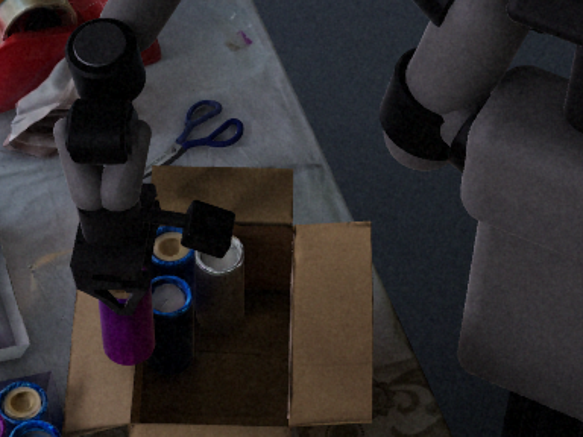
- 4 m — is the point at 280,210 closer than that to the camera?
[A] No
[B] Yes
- B
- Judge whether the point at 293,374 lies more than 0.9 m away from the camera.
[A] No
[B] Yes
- B
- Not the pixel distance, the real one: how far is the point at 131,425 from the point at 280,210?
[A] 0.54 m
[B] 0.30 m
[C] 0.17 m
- B
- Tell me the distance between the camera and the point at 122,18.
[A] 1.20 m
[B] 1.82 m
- B
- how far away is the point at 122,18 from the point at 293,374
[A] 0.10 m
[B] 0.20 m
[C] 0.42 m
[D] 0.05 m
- C
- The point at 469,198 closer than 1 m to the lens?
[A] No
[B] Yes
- A
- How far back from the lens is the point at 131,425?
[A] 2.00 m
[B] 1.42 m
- A
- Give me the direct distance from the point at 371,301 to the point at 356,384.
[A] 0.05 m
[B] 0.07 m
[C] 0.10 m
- C
